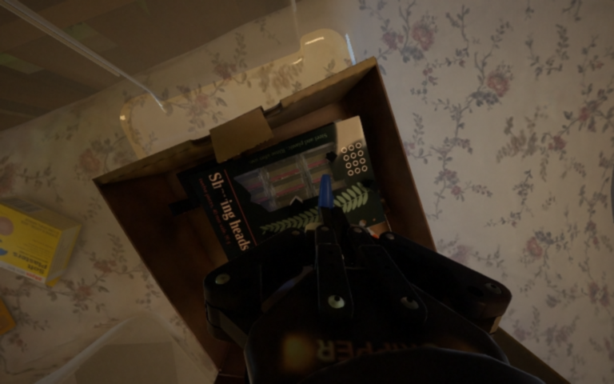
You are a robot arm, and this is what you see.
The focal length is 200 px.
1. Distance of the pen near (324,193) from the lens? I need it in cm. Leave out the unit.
16.1
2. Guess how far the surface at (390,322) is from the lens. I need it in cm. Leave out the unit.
6.9
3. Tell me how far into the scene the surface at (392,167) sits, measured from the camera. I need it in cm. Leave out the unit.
23.0
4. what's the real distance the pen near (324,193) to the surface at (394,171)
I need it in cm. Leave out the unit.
11.2
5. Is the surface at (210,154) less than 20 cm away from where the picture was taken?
No
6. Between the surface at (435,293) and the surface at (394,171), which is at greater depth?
surface at (394,171)
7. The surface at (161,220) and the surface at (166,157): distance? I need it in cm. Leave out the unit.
10.1
